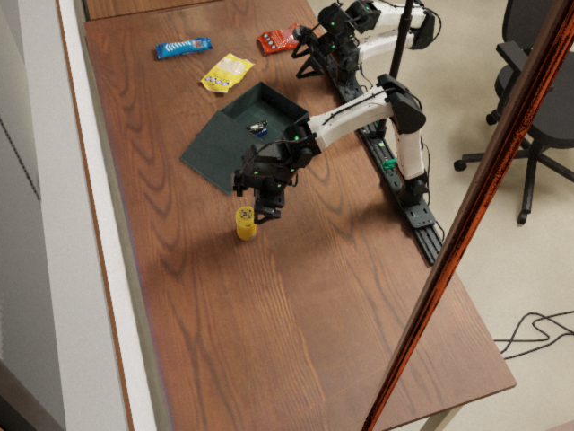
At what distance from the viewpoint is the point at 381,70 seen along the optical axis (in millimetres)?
3131

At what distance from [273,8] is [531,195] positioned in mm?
1329

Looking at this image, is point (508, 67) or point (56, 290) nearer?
point (56, 290)

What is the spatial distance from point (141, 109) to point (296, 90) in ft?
1.626

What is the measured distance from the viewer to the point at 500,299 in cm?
236.9

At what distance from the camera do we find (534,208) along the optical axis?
263.9cm

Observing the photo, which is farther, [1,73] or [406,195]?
[406,195]

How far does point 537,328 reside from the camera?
90.25 inches

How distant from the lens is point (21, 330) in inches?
32.37

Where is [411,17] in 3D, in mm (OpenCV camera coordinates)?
(304, -484, 1465)

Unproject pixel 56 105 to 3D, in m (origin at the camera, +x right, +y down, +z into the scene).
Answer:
(-0.516, -0.246, 1.352)

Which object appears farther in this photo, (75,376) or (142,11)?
(142,11)

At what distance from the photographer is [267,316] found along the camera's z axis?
1480mm

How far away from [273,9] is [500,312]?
1.442m

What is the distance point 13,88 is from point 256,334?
75.5cm

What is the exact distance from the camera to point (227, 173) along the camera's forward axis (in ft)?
5.597

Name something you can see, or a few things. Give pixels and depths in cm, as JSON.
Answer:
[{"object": "yellow candy bag", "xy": [224, 67], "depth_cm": 196.3}, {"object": "blue cookie pack", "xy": [164, 50], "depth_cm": 199.2}]

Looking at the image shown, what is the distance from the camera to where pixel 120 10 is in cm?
214.8
